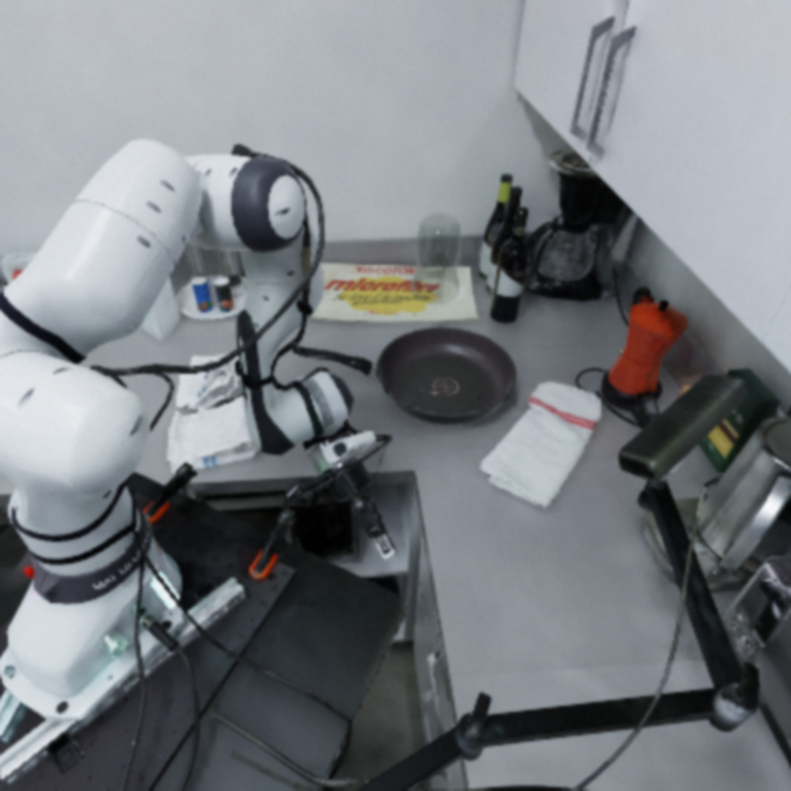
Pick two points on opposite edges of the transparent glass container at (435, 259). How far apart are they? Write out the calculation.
Actual size ≈ 24.1 cm
Opposite edges: (434, 304), (438, 212)
Apparent size = √((438 − 434)² + (304 − 212)²) = 92 px
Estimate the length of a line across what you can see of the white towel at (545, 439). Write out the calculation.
Actual size ≈ 14.3 cm
Opposite edges: (518, 422), (577, 461)
Apparent size = √((577 − 518)² + (461 − 422)²) = 71 px
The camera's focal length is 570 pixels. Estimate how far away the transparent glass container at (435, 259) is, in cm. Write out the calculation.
Depth = focal length × actual size / apparent size = 570 × 24.1 / 92 = 149.3 cm
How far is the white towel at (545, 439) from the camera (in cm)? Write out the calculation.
Depth = focal length × actual size / apparent size = 570 × 14.3 / 71 = 114.8 cm
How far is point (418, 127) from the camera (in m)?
1.464
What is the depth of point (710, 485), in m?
1.096
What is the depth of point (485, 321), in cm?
151.5
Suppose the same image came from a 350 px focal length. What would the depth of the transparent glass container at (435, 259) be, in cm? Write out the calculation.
Depth = focal length × actual size / apparent size = 350 × 24.1 / 92 = 91.7 cm
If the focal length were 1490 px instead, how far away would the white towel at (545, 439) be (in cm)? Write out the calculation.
Depth = focal length × actual size / apparent size = 1490 × 14.3 / 71 = 300.1 cm
